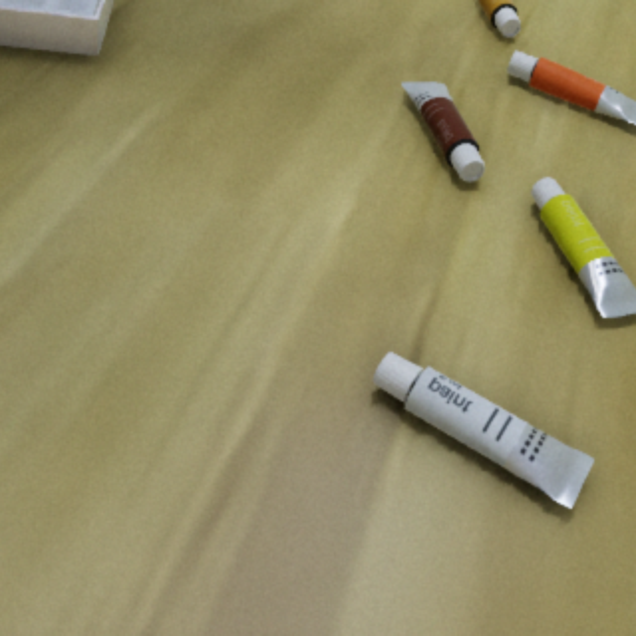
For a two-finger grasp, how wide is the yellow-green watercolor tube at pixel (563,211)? 1.3 cm
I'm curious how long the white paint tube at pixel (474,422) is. 5.3 cm
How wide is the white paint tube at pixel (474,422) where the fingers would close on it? 1.4 cm
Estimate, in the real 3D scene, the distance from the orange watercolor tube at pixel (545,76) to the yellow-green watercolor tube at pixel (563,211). 9.9 cm
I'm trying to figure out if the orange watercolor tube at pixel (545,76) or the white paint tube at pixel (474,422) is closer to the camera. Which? the white paint tube
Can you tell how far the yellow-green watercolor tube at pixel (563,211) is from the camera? 29.7 cm
